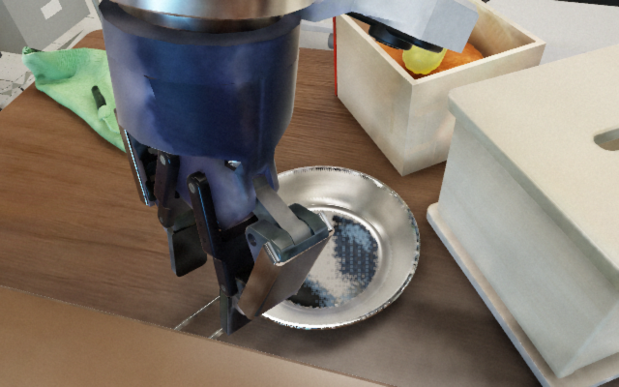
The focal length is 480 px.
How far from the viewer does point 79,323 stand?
17.3 centimetres

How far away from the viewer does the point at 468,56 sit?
1.280 feet

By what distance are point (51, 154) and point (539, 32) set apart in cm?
185.5

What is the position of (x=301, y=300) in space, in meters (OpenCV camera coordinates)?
(-0.005, 0.071, 0.318)

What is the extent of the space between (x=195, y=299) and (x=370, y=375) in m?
0.127

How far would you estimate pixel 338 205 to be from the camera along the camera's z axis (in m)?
0.372

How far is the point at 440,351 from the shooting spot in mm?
290

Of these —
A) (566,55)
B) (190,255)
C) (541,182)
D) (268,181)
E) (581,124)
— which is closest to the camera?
(268,181)

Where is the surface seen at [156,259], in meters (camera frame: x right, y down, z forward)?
(-0.112, 0.049, 0.350)

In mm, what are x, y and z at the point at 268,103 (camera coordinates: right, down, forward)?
(-15, -34, 179)

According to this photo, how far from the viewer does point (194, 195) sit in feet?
0.693

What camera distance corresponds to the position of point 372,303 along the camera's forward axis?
29.9 centimetres

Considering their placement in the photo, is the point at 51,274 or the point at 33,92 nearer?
the point at 51,274

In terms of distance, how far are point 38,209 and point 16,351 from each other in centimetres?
25.8

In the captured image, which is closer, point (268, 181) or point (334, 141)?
point (268, 181)

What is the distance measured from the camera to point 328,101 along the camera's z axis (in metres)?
0.466

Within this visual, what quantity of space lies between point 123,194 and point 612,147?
1.237 feet

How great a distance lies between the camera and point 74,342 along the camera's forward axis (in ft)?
0.553

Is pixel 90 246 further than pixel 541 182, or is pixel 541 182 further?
pixel 90 246

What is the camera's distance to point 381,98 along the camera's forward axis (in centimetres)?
37.6

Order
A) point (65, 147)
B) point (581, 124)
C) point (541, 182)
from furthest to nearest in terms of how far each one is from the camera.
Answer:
point (65, 147)
point (581, 124)
point (541, 182)

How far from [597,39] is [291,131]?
177.0cm

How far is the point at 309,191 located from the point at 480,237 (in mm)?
132
